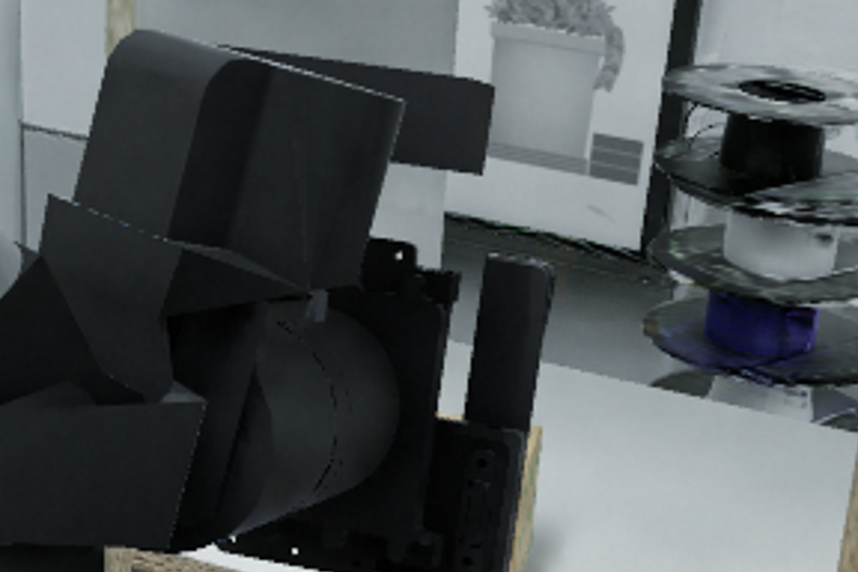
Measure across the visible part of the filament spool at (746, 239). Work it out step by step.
Physical size ≈ 17.5 cm
Endpoints: (658, 236), (857, 244)
Size in the image = sqrt((857 - 658)^2 + (244 - 236)^2) = 199 px
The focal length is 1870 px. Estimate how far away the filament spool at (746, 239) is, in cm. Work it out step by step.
Distance from the camera = focal length * physical size / size in the image = 1870 * 17.5 / 199 = 164.4 cm
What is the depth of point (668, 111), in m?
1.747
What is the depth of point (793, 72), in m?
1.610
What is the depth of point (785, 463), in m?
0.897
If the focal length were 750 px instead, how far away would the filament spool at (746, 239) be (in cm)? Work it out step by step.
Distance from the camera = focal length * physical size / size in the image = 750 * 17.5 / 199 = 66.0 cm
